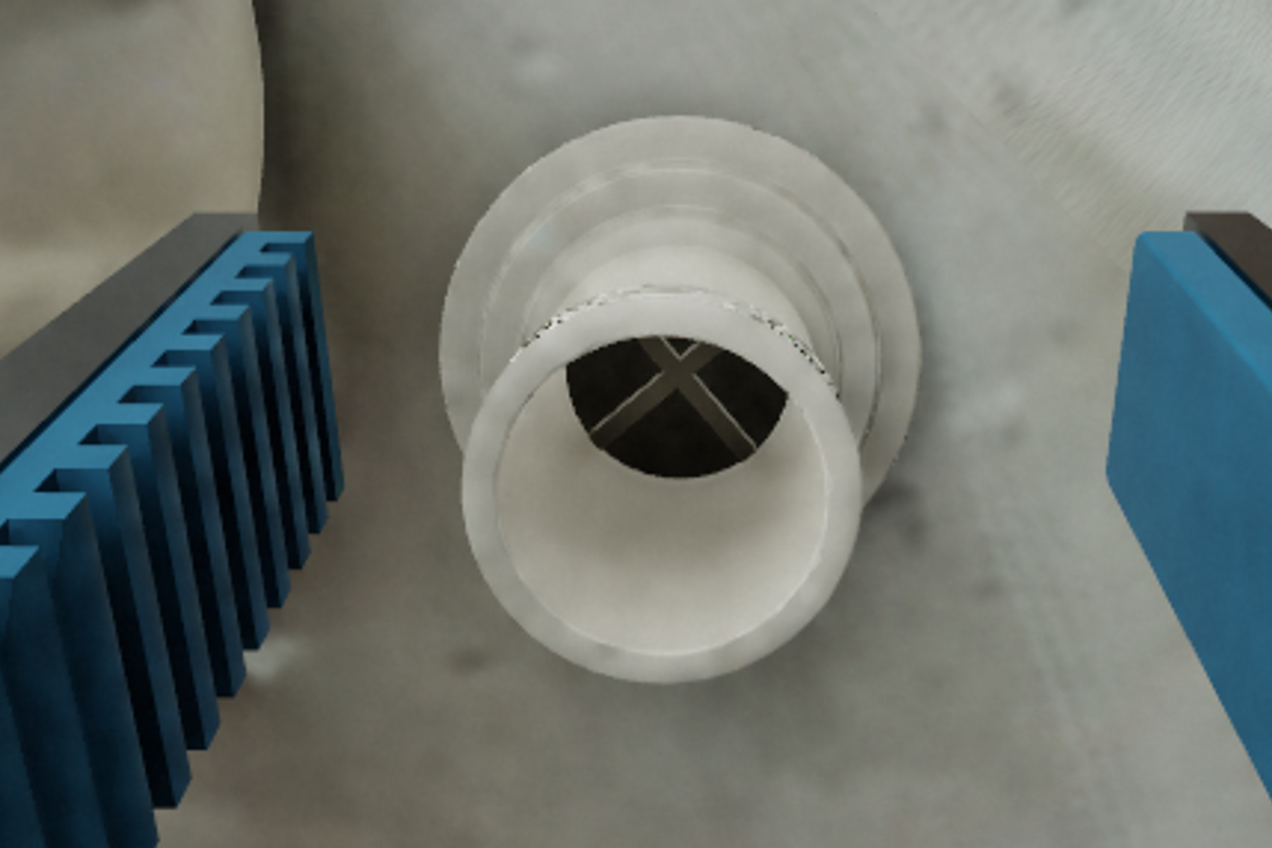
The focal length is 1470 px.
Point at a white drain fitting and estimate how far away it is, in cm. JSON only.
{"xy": [621, 214], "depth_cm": 14.6}
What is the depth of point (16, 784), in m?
0.048
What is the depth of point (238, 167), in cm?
13.7
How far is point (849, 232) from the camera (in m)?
0.150
